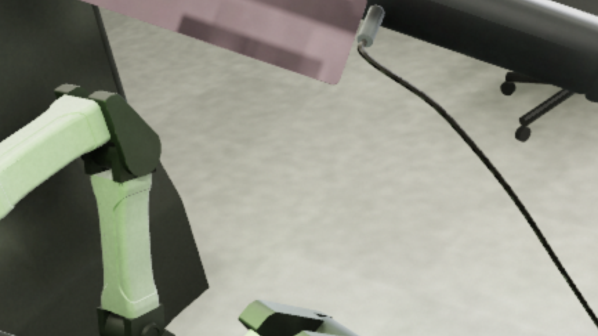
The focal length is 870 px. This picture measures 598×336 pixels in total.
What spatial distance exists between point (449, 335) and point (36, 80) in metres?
1.249

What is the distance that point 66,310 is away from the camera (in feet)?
7.329

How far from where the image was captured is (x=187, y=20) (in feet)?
1.693

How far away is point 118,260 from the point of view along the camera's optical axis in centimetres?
115.6

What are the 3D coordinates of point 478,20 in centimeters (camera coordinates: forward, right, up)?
(50.2, 10.3, 8.4)

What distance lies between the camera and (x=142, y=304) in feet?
3.868

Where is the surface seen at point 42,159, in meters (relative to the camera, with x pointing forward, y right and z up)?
(1.012, -0.293, 0.008)

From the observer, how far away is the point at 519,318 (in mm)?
2328

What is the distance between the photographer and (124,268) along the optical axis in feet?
3.791

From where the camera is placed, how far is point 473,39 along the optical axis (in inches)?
20.00

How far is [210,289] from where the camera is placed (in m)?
2.659

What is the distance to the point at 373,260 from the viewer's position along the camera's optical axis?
2.652 meters

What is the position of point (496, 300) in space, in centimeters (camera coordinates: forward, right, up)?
(240.6, 55.8, -37.3)
